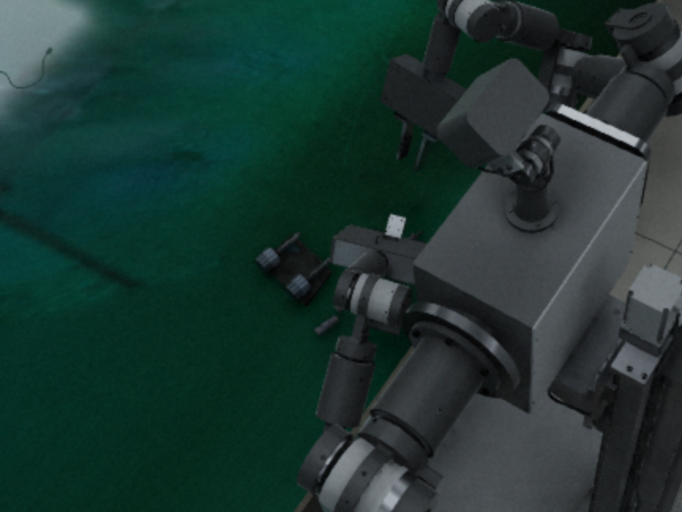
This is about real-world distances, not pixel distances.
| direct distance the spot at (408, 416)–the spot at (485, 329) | 0.15 metres |
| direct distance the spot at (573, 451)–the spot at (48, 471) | 0.98 metres |
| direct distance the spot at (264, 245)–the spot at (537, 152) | 0.80 metres |
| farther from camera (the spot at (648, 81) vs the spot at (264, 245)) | the spot at (264, 245) |
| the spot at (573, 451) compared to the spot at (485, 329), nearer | the spot at (485, 329) |
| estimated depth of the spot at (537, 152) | 1.23 metres |
